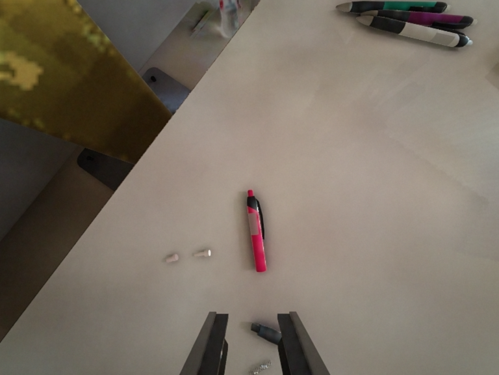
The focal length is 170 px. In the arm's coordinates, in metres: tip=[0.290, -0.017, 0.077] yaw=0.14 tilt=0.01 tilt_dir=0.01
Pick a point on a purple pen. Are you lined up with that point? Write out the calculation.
Purple pen: at (435, 20)
Where the gripper would land: (250, 276)
Offset right in the image ≈ 0.219 m
Offset up in the image ≈ 0.292 m
Image right, in the arm's axes = (cos(yaw), sin(yaw)) = (cos(0.14), sin(0.14)) = (0.990, 0.140)
Image up, in the arm's axes = (-sin(yaw), cos(yaw)) = (-0.140, 0.990)
Move = offset right × image right + offset up × image up = 0.219 × (0.990, 0.140) + 0.292 × (-0.140, 0.990) = (0.176, 0.320) m
Goal = tip + move = (0.290, -0.017) + (0.176, 0.320) = (0.466, 0.303) m
Length of the move = √(0.176² + 0.320²) = 0.365 m
Lined up (within 0.02 m)? 0.365 ≥ 0.02, so no
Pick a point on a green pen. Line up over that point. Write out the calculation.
Green pen: at (354, 6)
Where the gripper would land: (250, 276)
Offset right in the image ≈ 0.123 m
Offset up in the image ≈ 0.310 m
Image right, in the arm's axes = (cos(yaw), sin(yaw)) = (cos(0.14), sin(0.14)) = (0.990, 0.140)
Image up, in the arm's axes = (-sin(yaw), cos(yaw)) = (-0.140, 0.990)
Move = offset right × image right + offset up × image up = 0.123 × (0.990, 0.140) + 0.310 × (-0.140, 0.990) = (0.078, 0.324) m
Goal = tip + move = (0.290, -0.017) + (0.078, 0.324) = (0.368, 0.307) m
Length of the move = √(0.078² + 0.324²) = 0.333 m
Lined up to begin with (within 0.02 m)? 0.333 ≥ 0.02, so no
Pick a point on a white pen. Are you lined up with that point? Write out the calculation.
White pen: at (409, 28)
Where the gripper would land: (250, 276)
Offset right in the image ≈ 0.186 m
Offset up in the image ≈ 0.280 m
Image right, in the arm's axes = (cos(yaw), sin(yaw)) = (cos(0.14), sin(0.14)) = (0.990, 0.140)
Image up, in the arm's axes = (-sin(yaw), cos(yaw)) = (-0.140, 0.990)
Move = offset right × image right + offset up × image up = 0.186 × (0.990, 0.140) + 0.280 × (-0.140, 0.990) = (0.145, 0.303) m
Goal = tip + move = (0.290, -0.017) + (0.145, 0.303) = (0.435, 0.286) m
Length of the move = √(0.145² + 0.303²) = 0.336 m
Lined up (within 0.02 m)? 0.336 ≥ 0.02, so no
